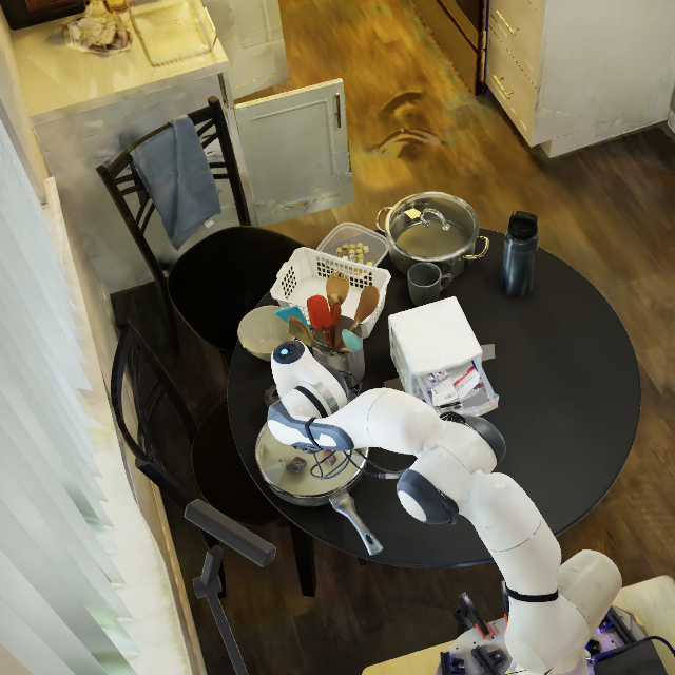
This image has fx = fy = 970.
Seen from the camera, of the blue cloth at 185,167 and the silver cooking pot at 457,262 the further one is the blue cloth.
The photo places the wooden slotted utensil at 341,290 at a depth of two hundred forty-one centimetres.
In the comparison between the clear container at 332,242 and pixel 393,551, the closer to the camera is pixel 393,551.
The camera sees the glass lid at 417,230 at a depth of two hundred sixty-two centimetres.
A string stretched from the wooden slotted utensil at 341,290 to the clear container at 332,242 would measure thirty-eight centimetres.
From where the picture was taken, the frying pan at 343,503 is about two hundred twenty-two centimetres away.
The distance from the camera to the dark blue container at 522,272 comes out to two hundred fifty-three centimetres.
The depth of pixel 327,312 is two hundred forty-one centimetres.
